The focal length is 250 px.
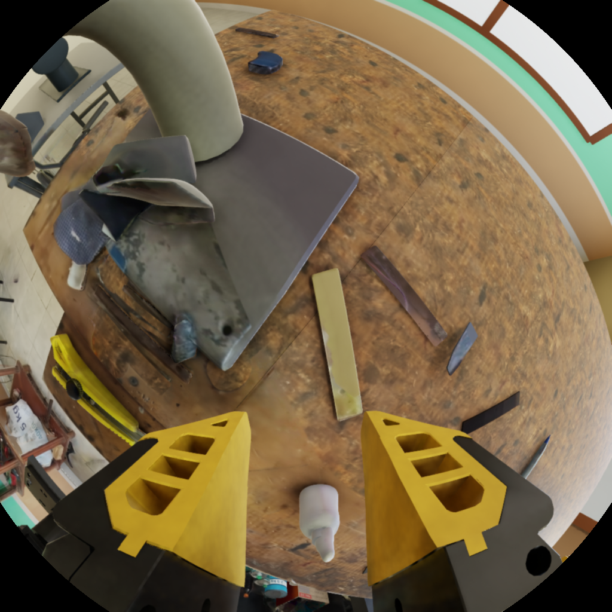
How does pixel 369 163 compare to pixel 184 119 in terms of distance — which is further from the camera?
pixel 369 163

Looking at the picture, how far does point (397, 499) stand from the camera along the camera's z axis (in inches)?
1.58

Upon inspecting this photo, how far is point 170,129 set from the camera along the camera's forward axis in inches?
4.58

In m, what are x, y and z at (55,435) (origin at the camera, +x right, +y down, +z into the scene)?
(-1.446, 0.746, 0.776)

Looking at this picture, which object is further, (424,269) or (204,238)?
(424,269)

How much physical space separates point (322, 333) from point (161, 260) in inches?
4.84

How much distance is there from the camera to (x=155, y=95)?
3.43 inches

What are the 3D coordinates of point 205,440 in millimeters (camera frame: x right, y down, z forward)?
(-29, 38, 60)

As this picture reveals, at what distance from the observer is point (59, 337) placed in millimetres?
149

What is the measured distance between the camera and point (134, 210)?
4.89 inches

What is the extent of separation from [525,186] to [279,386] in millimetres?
339

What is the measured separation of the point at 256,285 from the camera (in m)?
0.155

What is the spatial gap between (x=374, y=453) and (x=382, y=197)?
175 mm

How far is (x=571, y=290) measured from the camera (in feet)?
0.621

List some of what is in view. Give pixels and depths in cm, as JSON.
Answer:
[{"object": "white bottle", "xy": [324, 499], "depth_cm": 14.2}, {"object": "brownish purple flat strip", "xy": [395, 278], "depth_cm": 17.2}, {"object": "yellow utility knife", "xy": [106, 412], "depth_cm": 15.9}, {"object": "pale yellow-green strip", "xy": [340, 382], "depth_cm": 16.6}]

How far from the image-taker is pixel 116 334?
0.521 ft

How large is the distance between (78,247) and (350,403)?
9.97 inches

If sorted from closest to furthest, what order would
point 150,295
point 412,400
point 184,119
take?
1. point 184,119
2. point 150,295
3. point 412,400
